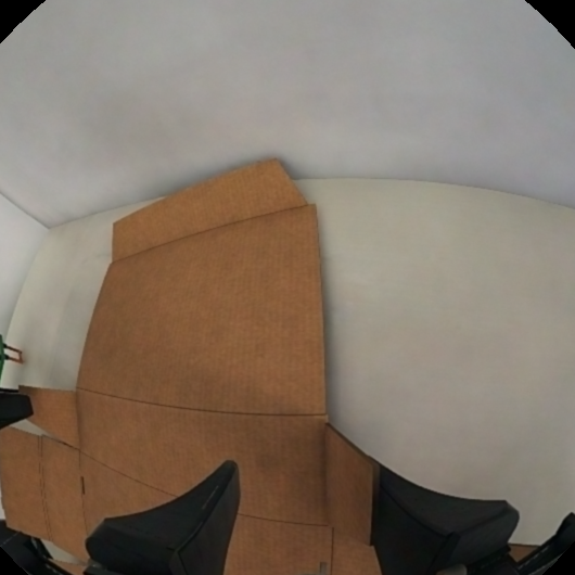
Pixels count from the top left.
Query: Which is the more faraway one, the surface at (307,78) or the surface at (58,380)?
A) the surface at (307,78) B) the surface at (58,380)
Result: B) the surface at (58,380)
Query: If I'm looking through this camera, how far away is the surface at (342,394)?
A) 7.9 cm B) 11.3 cm C) 16.1 cm D) 5.5 cm
Result: C) 16.1 cm
Query: Along the viewing direction, how far away is the surface at (190,150)?
A) 5.2 cm B) 52.3 cm C) 11.3 cm D) 24.3 cm
Result: D) 24.3 cm
Query: Which sits further from the lens, the surface at (498,403) or the surface at (80,182)?
A) the surface at (80,182) B) the surface at (498,403)
Result: A) the surface at (80,182)
Query: Check whether the distance from the camera to the surface at (225,380) is below 40 cm.
A) No B) Yes
Result: B) Yes
Query: How far apart, point to point, are the surface at (498,403) and the surface at (58,380)?
A) 78.0 cm B) 22.1 cm C) 51.3 cm D) 33.7 cm
Result: C) 51.3 cm
